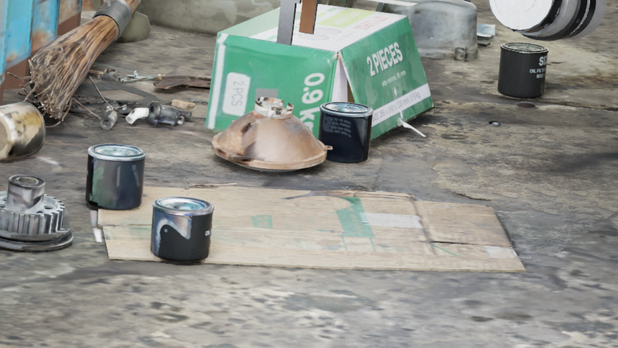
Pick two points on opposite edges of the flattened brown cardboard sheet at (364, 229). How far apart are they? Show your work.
True span ≈ 47.7 cm
Opposite edges: (98, 217), (510, 236)
Apparent span = √((510 − 98)² + (236 − 217)²) = 412 px
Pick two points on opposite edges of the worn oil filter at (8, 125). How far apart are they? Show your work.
True span ≈ 6.6 cm
Opposite edges: (4, 105), (16, 158)
Apparent span = √((16 − 4)² + (158 − 105)²) = 54 px
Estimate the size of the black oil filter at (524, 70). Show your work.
True span ≈ 6.5 cm
Opposite edges: (499, 68), (545, 72)
Apparent span = √((545 − 499)² + (72 − 68)²) = 46 px
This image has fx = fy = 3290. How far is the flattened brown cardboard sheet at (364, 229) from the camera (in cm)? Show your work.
Distance from the camera = focal length × true span ÷ apparent span = 3290 × 47.7 ÷ 412 = 380.9 cm
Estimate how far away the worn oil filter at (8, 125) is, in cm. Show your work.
Distance from the camera = focal length × true span ÷ apparent span = 3290 × 6.6 ÷ 54 = 402.1 cm
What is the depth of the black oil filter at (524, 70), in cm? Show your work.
Distance from the camera = focal length × true span ÷ apparent span = 3290 × 6.5 ÷ 46 = 464.9 cm
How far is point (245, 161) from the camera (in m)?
4.00
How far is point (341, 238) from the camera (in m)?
3.72
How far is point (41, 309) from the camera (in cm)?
335.5
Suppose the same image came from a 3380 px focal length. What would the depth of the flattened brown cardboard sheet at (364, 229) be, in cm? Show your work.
Distance from the camera = focal length × true span ÷ apparent span = 3380 × 47.7 ÷ 412 = 391.3 cm
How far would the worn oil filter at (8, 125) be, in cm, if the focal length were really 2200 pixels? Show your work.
Distance from the camera = focal length × true span ÷ apparent span = 2200 × 6.6 ÷ 54 = 268.9 cm
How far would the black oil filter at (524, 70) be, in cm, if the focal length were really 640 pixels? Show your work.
Distance from the camera = focal length × true span ÷ apparent span = 640 × 6.5 ÷ 46 = 90.4 cm
